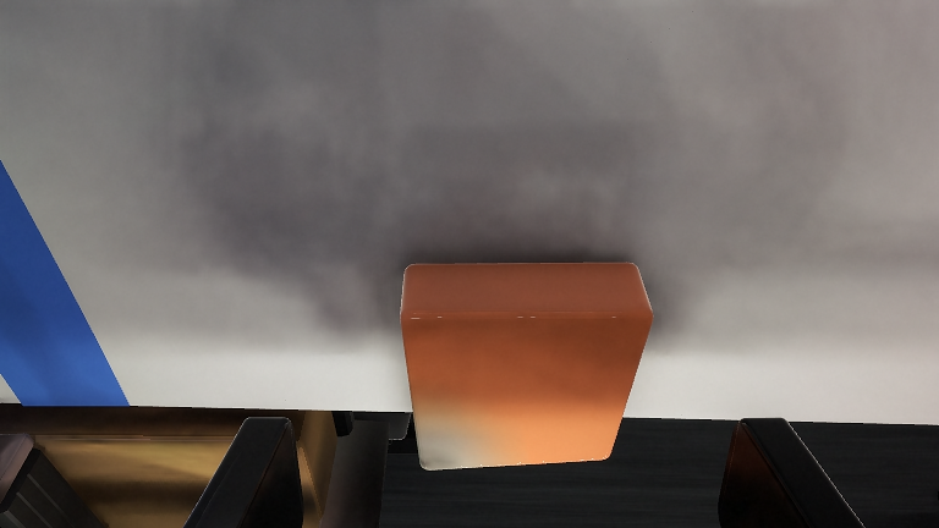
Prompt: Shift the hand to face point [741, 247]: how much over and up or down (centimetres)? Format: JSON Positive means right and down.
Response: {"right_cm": 4, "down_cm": -3}

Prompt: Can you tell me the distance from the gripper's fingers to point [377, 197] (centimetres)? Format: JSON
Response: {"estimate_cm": 5}

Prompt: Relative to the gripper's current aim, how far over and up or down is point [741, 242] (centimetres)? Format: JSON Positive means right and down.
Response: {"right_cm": 4, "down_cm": -3}

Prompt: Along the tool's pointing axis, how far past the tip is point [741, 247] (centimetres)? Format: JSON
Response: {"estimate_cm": 1}

